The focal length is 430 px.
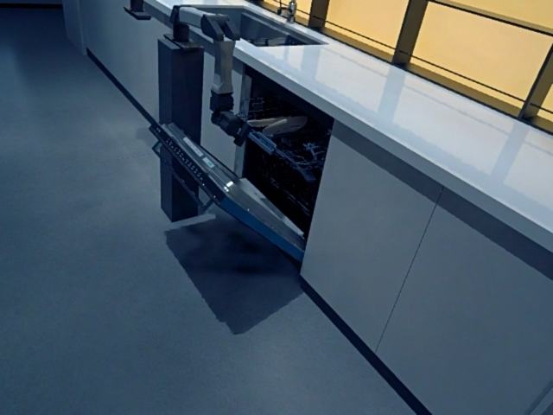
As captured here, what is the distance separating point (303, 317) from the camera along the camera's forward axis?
174.9 cm

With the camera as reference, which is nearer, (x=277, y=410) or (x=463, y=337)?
(x=463, y=337)

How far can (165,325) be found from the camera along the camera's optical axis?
1627mm

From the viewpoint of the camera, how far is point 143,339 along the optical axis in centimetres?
156.4

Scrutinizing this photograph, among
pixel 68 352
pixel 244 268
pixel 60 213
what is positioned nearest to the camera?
pixel 68 352

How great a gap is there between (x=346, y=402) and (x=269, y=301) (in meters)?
0.505

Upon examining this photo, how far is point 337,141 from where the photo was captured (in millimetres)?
1453

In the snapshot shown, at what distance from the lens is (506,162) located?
1202 mm

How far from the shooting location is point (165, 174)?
205.2 centimetres

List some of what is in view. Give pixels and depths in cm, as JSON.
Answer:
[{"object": "dishwasher rack", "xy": [289, 148], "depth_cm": 180.4}, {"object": "dishwasher door", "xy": [195, 156], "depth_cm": 152.7}, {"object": "plate", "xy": [301, 120], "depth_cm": 172.4}]

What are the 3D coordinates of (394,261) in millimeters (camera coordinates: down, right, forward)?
(170, 370, 1362)

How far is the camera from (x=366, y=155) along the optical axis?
1.356 meters

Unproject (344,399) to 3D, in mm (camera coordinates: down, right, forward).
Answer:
(651, 231, 1476)

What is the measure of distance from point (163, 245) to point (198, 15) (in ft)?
3.281

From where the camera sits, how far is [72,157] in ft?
8.242

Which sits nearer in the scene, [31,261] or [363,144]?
[363,144]

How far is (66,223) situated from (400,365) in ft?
5.174

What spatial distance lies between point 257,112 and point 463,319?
124.0 cm
